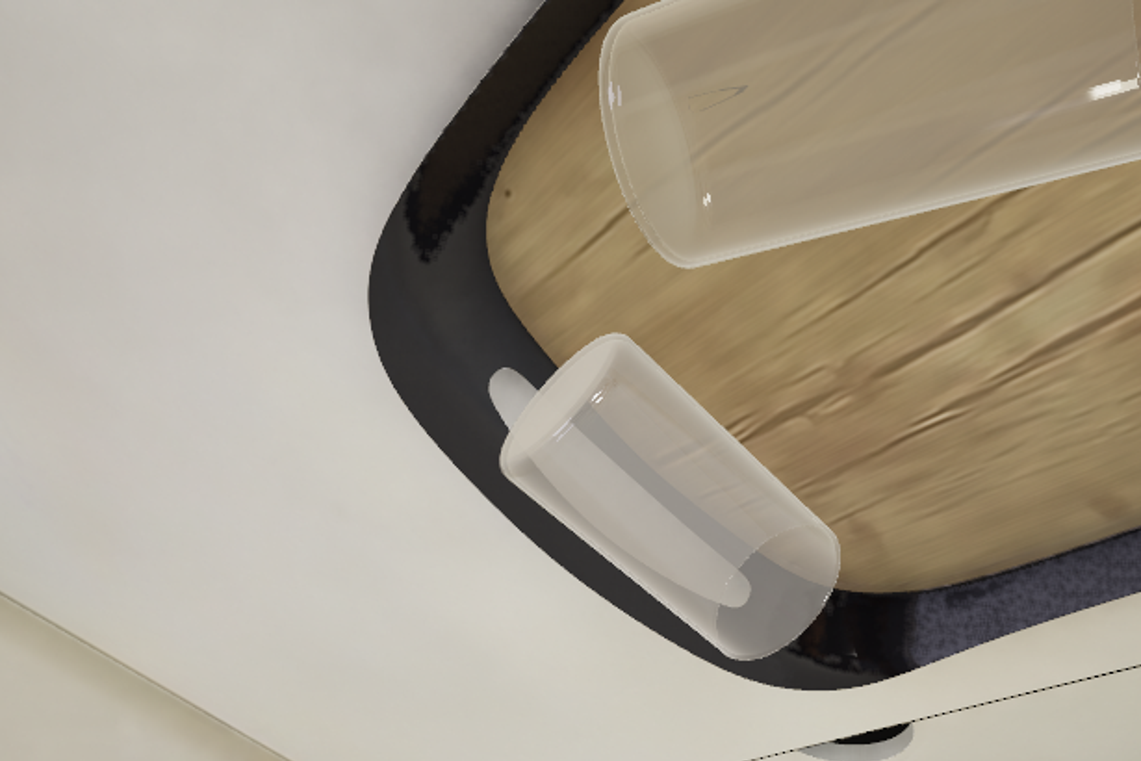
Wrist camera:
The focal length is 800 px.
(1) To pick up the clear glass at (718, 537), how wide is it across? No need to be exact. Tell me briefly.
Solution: 6 cm, roughly.
